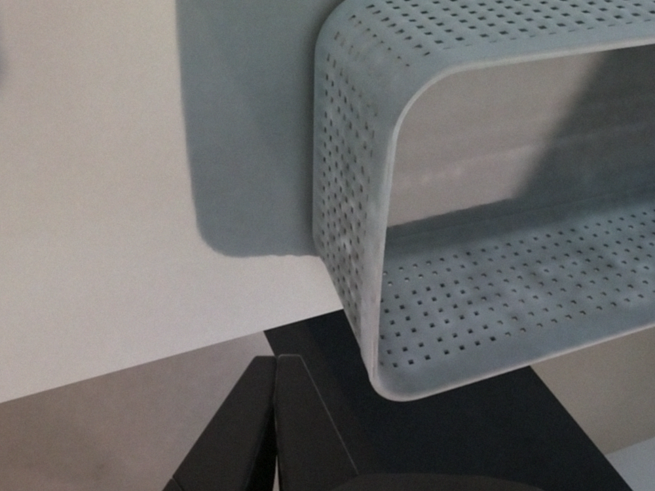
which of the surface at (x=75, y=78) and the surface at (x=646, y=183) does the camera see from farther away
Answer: surface at (x=646, y=183)
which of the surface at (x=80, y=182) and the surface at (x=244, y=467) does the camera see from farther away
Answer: surface at (x=80, y=182)
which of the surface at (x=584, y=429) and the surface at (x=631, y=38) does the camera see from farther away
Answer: surface at (x=584, y=429)
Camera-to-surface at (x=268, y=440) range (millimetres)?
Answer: 126
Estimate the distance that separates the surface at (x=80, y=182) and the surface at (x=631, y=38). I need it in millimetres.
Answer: 139
